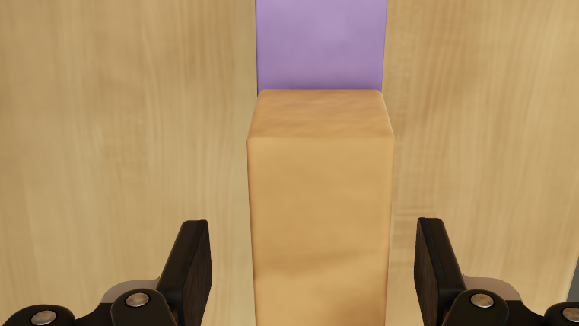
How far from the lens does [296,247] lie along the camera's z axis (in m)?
0.168

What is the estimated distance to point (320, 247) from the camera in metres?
0.168

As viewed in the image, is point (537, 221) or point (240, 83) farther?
point (537, 221)

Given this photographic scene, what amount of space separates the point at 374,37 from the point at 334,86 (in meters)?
0.018

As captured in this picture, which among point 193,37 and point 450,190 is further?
point 450,190

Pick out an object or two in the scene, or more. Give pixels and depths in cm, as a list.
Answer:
- small wooden arch block [334, 299]: 17.5 cm

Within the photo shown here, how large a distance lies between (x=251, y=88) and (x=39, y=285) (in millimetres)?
206

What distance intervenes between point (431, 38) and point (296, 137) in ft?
0.773

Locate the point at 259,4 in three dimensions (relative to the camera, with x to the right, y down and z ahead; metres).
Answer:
(-0.008, -0.044, 0.180)

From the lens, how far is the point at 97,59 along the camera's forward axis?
1.247 ft

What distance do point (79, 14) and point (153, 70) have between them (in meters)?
0.049

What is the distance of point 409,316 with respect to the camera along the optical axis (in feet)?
1.470

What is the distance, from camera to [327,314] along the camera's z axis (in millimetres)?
177

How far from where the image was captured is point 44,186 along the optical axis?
415 mm

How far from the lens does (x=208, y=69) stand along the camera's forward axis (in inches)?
14.96

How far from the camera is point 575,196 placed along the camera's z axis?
40.5cm

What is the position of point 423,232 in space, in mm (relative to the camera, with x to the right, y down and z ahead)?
(36, 19, 170)

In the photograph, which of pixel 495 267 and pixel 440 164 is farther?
pixel 495 267
